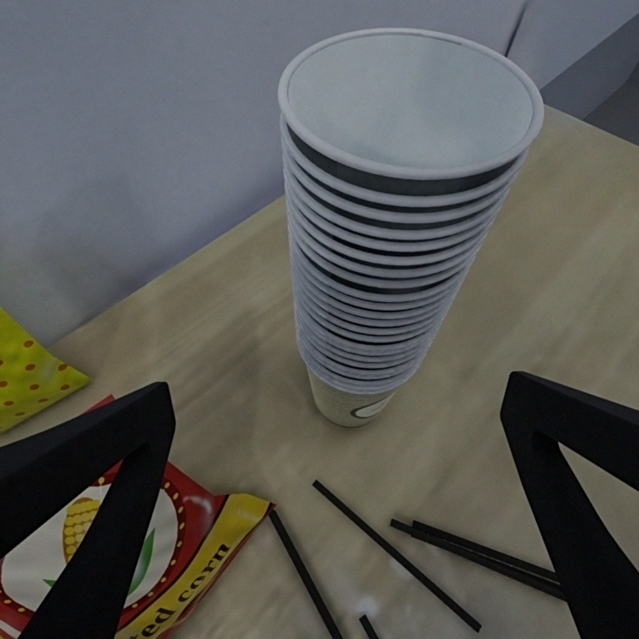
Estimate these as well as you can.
Input: depth of the surface at (379, 258)
Options: 8.2 inches | 4.7 inches
Output: 4.7 inches
Input: What is the distance between the camera and the surface at (342, 339)?
Options: 3.1 inches | 6.6 inches | 14.3 inches
Output: 6.6 inches
Input: So how far is the surface at (624, 468) from the surface at (379, 258)?
Options: 1.5 inches | 3.0 inches | 6.3 inches
Output: 3.0 inches
Input: Please tell me the depth of the surface at (541, 513) as seen from the camera.
Options: 3.3 inches | 21.1 inches | 6.1 inches | 11.4 inches
Output: 3.3 inches
Input: Is the surface at (624, 468) more in the foreground than the surface at (527, 566)?
Options: No | Yes
Output: Yes
